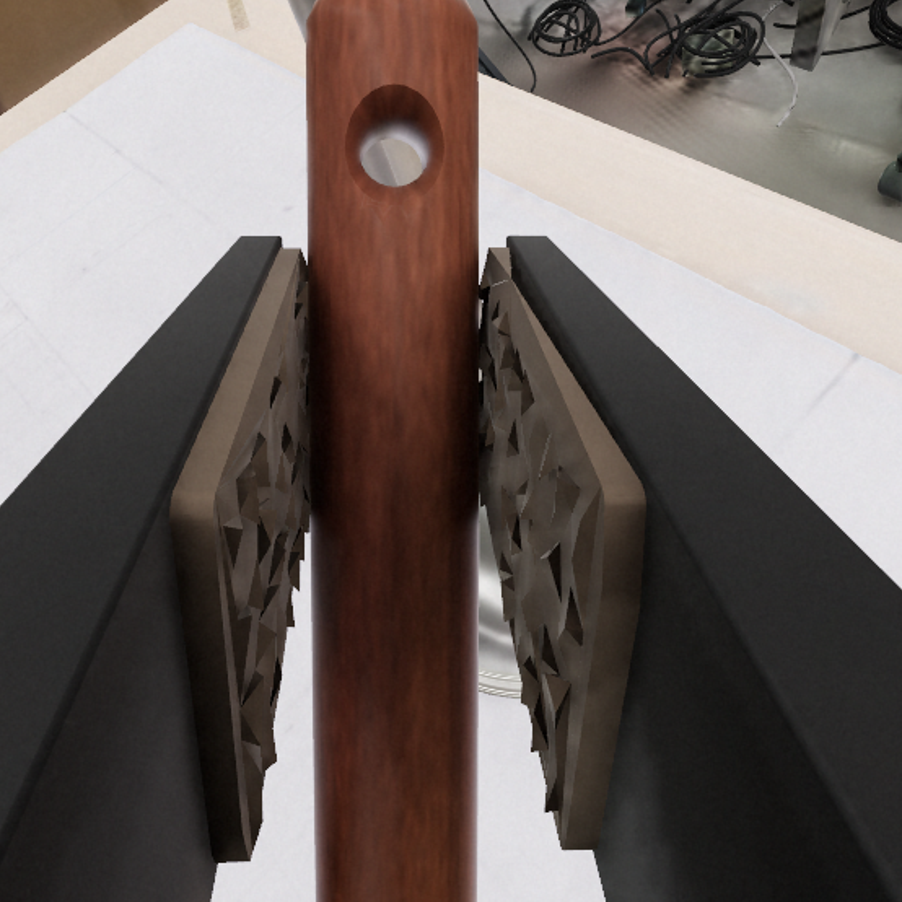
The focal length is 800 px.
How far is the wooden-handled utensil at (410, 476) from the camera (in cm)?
7.6
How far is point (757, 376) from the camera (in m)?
0.360
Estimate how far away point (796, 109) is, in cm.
135.8
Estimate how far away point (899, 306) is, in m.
0.386
